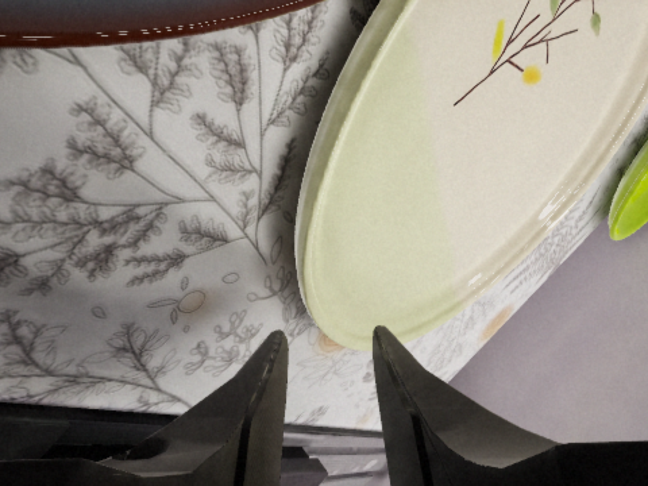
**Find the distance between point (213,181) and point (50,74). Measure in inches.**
1.8 inches

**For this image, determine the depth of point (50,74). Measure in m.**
0.089 meters

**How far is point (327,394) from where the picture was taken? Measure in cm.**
26.7 centimeters

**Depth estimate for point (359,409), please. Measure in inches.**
12.5 inches

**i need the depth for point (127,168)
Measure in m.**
0.109 meters

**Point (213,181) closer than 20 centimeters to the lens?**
yep

